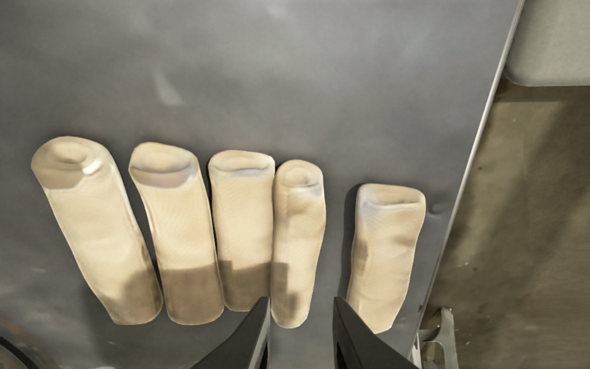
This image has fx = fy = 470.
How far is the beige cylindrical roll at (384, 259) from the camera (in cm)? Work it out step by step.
True size ≈ 3.0 cm
Endpoints: (351, 256), (413, 262)
Size in pixels = √((413 − 351)² + (262 − 256)²) = 62 px
Depth = focal length × true size / size in pixels = 470 × 3.0 / 62 = 22.7 cm
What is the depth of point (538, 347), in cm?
147.7
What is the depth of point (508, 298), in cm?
131.2
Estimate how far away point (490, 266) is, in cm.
122.1
